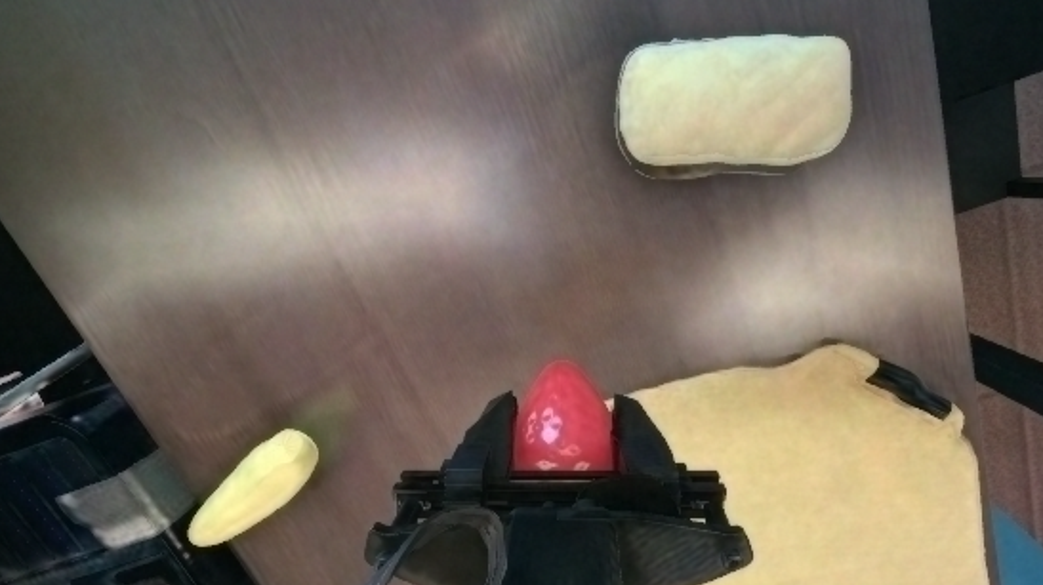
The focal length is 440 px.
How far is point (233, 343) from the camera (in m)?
0.24
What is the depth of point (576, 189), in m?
0.21
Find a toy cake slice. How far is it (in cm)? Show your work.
Location: (729, 100)
Edge pixels: (616, 111), (850, 101)
Apparent size = sqrt((850 - 616)^2 + (111 - 101)^2) = 234 px
Actual size: about 8.9 cm
Distance = focal length * actual size / apparent size = 440 * 8.9 / 234 = 16.7 cm
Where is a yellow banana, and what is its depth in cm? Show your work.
Location: (250, 484)
Edge pixels: (232, 472), (272, 512)
Apparent size = sqrt((272 - 232)^2 + (512 - 472)^2) = 57 px
Actual size: about 2.9 cm
Distance = focal length * actual size / apparent size = 440 * 2.9 / 57 = 22.4 cm
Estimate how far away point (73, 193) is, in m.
0.22
